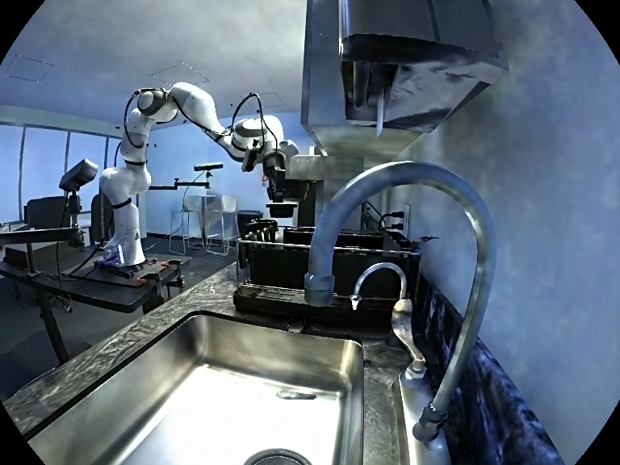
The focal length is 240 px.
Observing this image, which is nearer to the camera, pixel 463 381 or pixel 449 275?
pixel 463 381

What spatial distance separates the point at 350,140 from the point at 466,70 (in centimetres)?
58.9

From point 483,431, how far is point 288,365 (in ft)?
1.38

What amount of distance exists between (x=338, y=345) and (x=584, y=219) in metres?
0.46

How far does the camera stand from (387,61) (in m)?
0.20

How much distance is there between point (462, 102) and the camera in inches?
10.32

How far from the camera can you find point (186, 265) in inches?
41.77

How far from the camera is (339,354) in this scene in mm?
465

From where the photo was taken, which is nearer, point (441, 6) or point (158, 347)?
point (441, 6)

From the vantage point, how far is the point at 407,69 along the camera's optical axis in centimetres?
21.4

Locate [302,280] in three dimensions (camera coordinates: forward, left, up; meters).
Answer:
(0.492, 0.016, -0.099)

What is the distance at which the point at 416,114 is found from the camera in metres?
0.35

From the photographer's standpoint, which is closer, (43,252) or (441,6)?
(441,6)

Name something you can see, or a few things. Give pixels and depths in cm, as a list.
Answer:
- black round lid (288,207): 67.6 cm
- faucet handle (404,323): 36.6 cm

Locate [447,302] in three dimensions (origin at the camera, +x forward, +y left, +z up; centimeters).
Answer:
(37.2, -24.5, -12.4)

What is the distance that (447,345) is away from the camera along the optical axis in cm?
32.0

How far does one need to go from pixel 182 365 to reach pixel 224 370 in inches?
4.09

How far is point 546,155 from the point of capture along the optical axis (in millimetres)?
145
